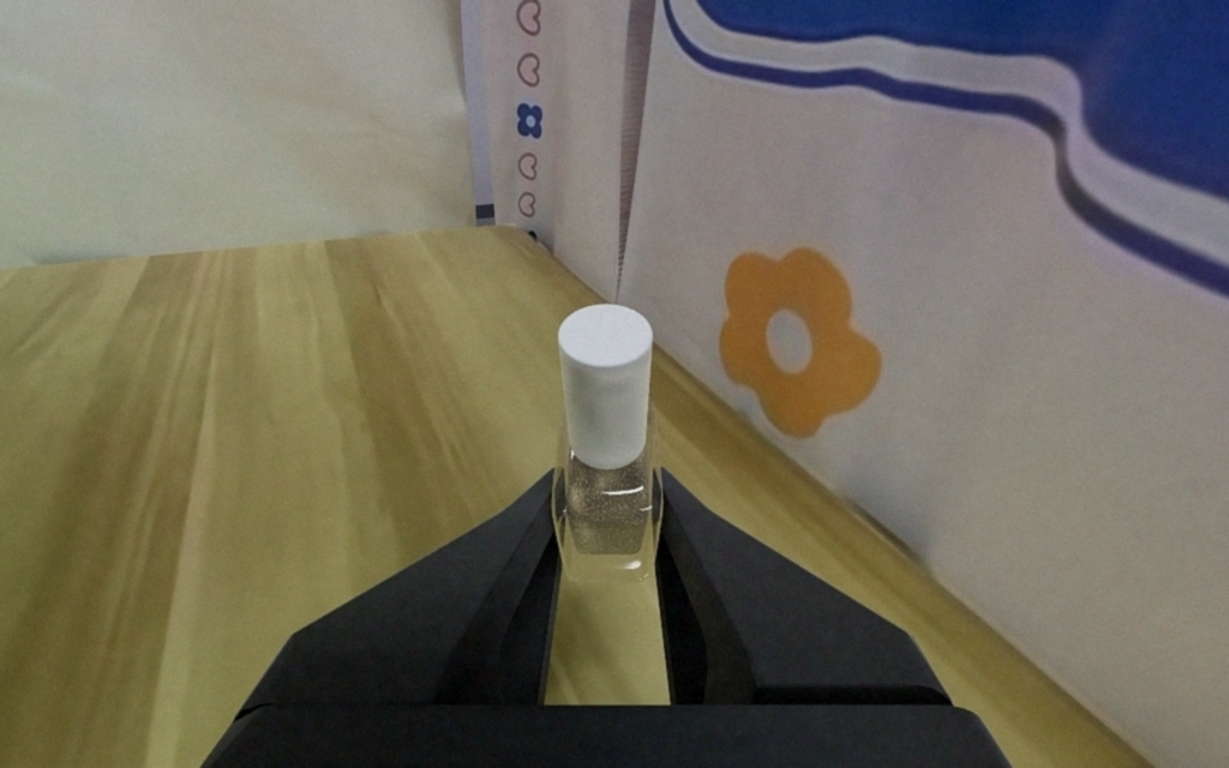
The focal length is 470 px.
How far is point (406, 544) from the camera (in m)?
0.211
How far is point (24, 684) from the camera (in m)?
0.157
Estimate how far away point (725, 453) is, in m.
0.277
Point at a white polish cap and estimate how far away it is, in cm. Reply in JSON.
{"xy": [611, 397], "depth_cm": 7.8}
